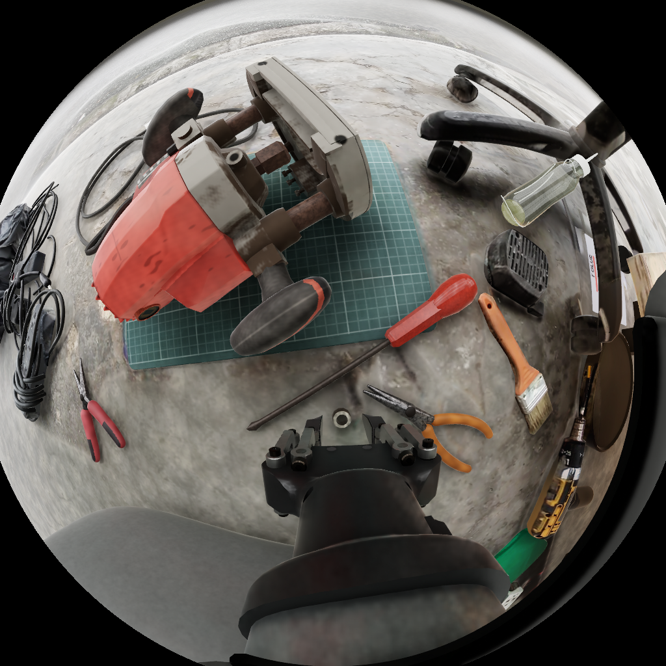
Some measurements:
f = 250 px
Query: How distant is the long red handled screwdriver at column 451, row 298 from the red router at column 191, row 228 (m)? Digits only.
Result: 0.229
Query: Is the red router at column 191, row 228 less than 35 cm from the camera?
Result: Yes
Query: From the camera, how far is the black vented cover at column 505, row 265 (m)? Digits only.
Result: 0.221
